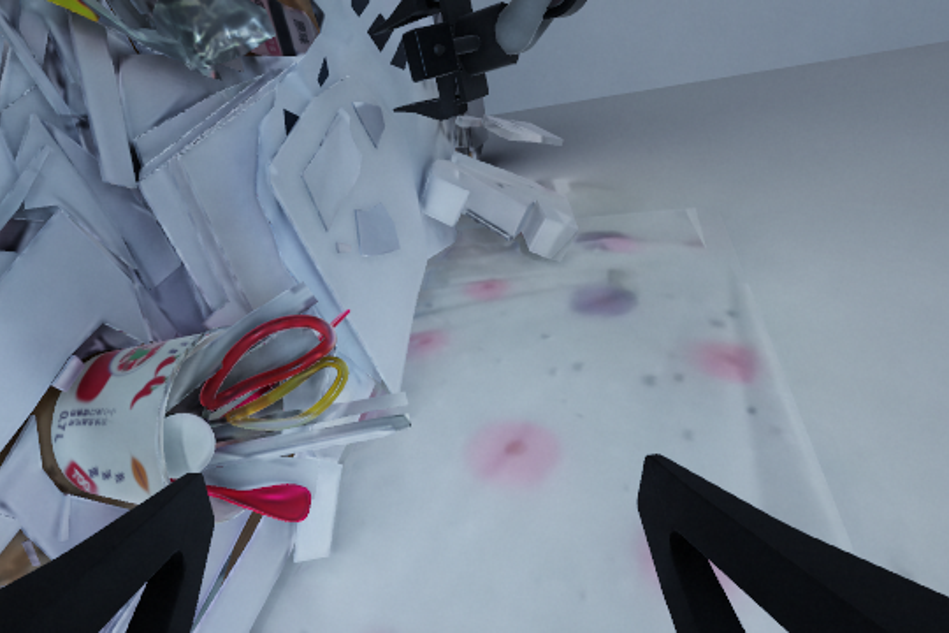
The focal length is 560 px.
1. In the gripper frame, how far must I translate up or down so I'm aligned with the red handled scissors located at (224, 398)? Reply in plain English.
The gripper's vertical error to the red handled scissors located at (224, 398), expressed in its own frame, is 12.7 cm down.
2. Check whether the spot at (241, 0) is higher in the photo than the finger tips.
Yes.
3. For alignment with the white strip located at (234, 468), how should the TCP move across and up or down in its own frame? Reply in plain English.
The alignment correction needed for the white strip located at (234, 468) in the gripper's frame is 12.3 cm to the left and 17.7 cm down.
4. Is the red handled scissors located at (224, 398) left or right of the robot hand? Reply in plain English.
With the gripper as reference, the red handled scissors located at (224, 398) sit to the left.
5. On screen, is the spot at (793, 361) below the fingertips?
No.
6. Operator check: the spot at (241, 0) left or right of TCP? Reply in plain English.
The spot at (241, 0) is positioned to the gripper's left.
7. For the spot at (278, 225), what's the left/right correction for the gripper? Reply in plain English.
To line the gripper up with the spot at (278, 225), it needs to move 11.7 cm to the left.
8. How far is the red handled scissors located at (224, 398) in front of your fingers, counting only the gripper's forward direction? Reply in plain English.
The fingertips would draw even with the red handled scissors located at (224, 398) after a forward move of 21.7 cm.
